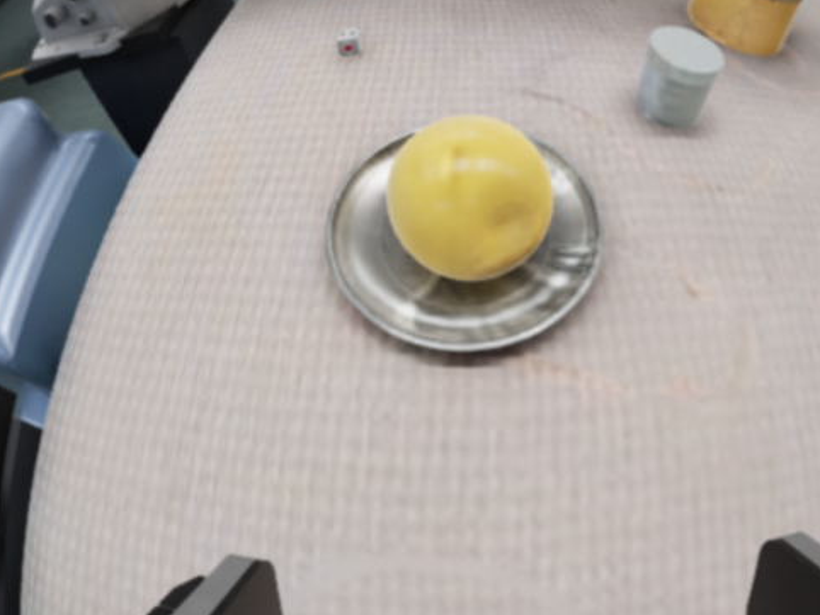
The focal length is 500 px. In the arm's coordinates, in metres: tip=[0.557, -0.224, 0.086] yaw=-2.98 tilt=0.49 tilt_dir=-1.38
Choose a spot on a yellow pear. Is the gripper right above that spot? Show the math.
Yellow pear: pixel (472, 203)
Going straight down, the gripper lands at: (497, 560)
Error right in the image ≈ -0.011 m
Error up in the image ≈ 0.126 m
Image right, in the arm's axes = (cos(yaw), sin(yaw)) = (cos(-2.98), sin(-2.98)) = (-0.987, -0.161)
Image up, in the arm's axes = (-sin(yaw), cos(yaw)) = (0.161, -0.987)
Move = error right × image right + error up × image up = -0.011 × (-0.987, -0.161) + 0.126 × (0.161, -0.987) = (0.031, -0.123) m
Target = tip + move = (0.557, -0.224) + (0.031, -0.123) = (0.588, -0.347) m
Distance to move = √(0.031² + (-0.123)²) = 0.127 m
Lined up (within 0.02 m)? 0.127 ≥ 0.02, so no
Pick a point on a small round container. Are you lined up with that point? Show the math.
Small round container: pixel (667, 104)
Going straight down, the gripper lands at: (497, 560)
Error right in the image ≈ 0.110 m
Error up in the image ≈ 0.239 m
Image right, in the arm's axes = (cos(yaw), sin(yaw)) = (cos(-2.98), sin(-2.98)) = (-0.987, -0.161)
Image up, in the arm's axes = (-sin(yaw), cos(yaw)) = (0.161, -0.987)
Move = error right × image right + error up × image up = 0.110 × (-0.987, -0.161) + 0.239 × (0.161, -0.987) = (-0.070, -0.254) m
Target = tip + move = (0.557, -0.224) + (-0.070, -0.254) = (0.487, -0.478) m
Distance to move = √((-0.070)² + (-0.254)²) = 0.263 m
Lined up (within 0.02 m)? 0.263 ≥ 0.02, so no
